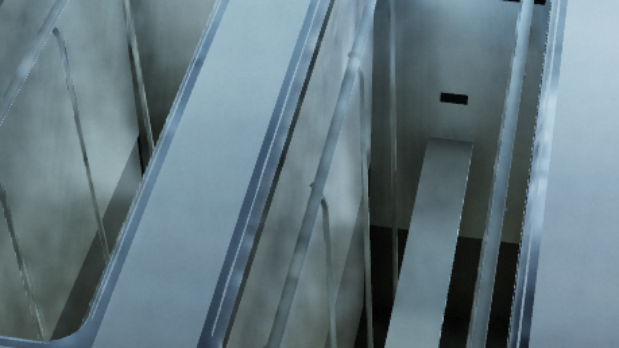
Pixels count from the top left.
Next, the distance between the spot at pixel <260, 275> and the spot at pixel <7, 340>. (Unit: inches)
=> around 1.5 inches
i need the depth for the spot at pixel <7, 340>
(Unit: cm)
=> around 18.1 centimetres
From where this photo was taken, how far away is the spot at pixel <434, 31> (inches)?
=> around 11.7 inches
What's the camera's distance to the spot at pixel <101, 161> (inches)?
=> around 12.1 inches
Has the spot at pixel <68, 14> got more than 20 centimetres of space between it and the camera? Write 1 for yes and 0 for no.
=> 1
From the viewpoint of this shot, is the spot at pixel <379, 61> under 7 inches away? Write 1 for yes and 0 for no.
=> 0
